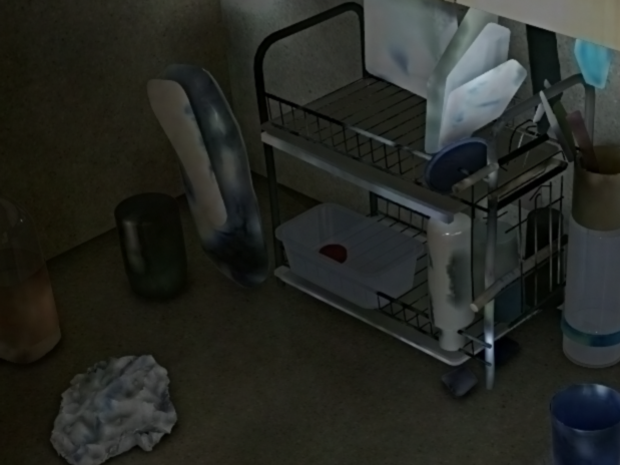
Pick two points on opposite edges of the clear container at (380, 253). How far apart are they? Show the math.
Real span ≈ 22.8 cm
Opposite edges: (281, 224), (412, 283)
Apparent span = sqrt((412 - 281)^2 + (283 - 224)^2) = 144 px
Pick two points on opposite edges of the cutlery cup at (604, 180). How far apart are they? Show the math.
Real span ≈ 11.9 cm
Opposite edges: (601, 231), (607, 145)
Apparent span = sqrt((607 - 601)^2 + (231 - 145)^2) = 86 px
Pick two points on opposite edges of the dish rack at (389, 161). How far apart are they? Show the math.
Real span ≈ 49.3 cm
Opposite edges: (259, 116), (559, 263)
Apparent span = sqrt((559 - 259)^2 + (263 - 116)^2) = 334 px
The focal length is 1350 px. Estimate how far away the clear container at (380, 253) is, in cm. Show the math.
Depth = focal length * real span / apparent span = 1350 * 22.8 / 144 = 213.8 cm
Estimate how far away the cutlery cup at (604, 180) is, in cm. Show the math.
Depth = focal length * real span / apparent span = 1350 * 11.9 / 86 = 186.8 cm
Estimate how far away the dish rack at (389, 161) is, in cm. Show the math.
Depth = focal length * real span / apparent span = 1350 * 49.3 / 334 = 199.3 cm
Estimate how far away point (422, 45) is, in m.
1.89
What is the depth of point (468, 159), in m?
1.72
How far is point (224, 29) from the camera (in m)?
2.33
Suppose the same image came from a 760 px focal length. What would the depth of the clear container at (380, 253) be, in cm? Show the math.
Depth = focal length * real span / apparent span = 760 * 22.8 / 144 = 120.3 cm
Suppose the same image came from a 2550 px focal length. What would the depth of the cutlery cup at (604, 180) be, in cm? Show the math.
Depth = focal length * real span / apparent span = 2550 * 11.9 / 86 = 352.8 cm
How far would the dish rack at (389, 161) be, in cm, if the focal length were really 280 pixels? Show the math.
Depth = focal length * real span / apparent span = 280 * 49.3 / 334 = 41.3 cm
